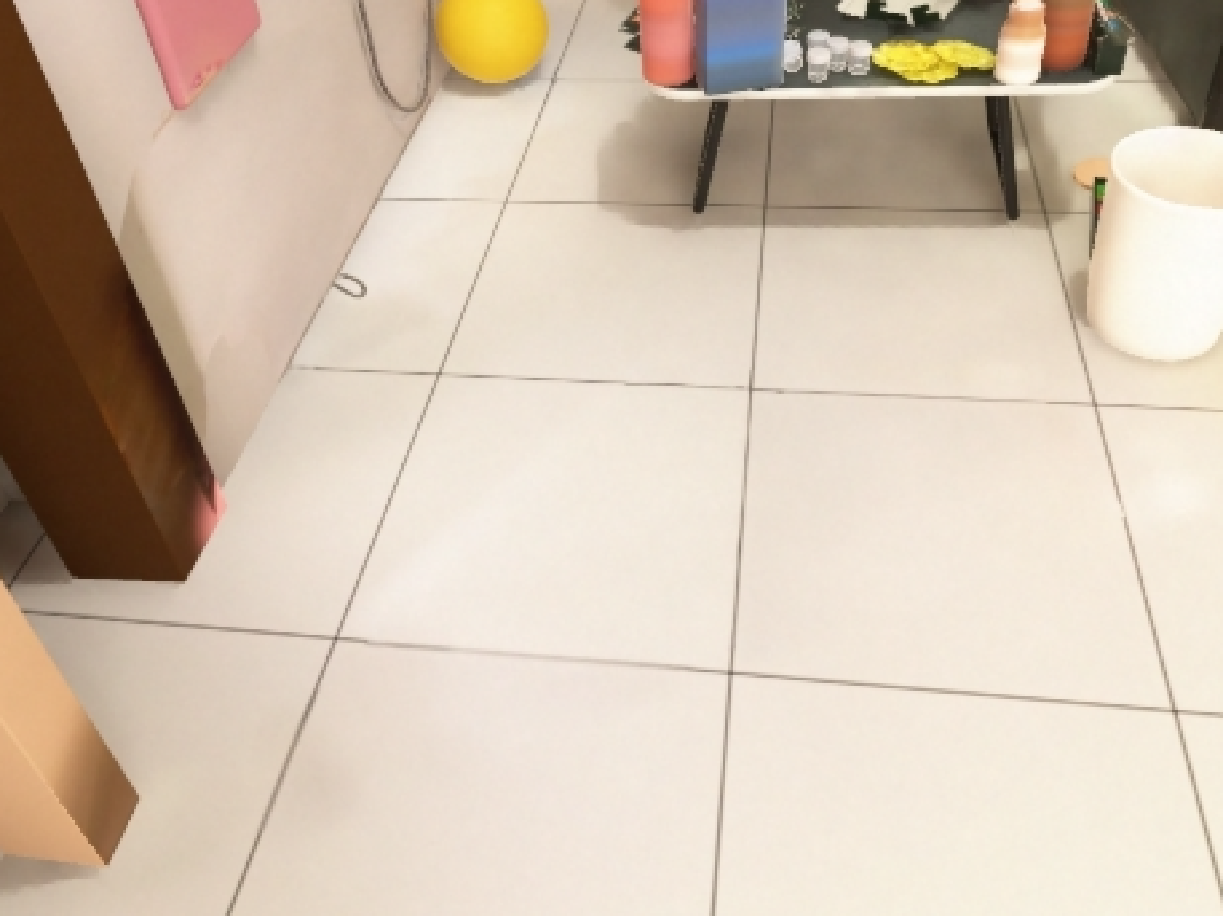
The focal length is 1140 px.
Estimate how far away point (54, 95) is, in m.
1.020
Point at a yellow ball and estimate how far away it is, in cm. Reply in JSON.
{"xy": [475, 41], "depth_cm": 196.5}
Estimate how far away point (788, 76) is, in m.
1.498
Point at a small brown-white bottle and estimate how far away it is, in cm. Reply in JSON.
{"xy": [1023, 25], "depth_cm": 138.4}
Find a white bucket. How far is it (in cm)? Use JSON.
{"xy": [1165, 194], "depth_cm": 142.3}
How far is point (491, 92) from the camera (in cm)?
206.8
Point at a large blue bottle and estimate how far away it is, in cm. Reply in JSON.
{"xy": [756, 46], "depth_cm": 143.2}
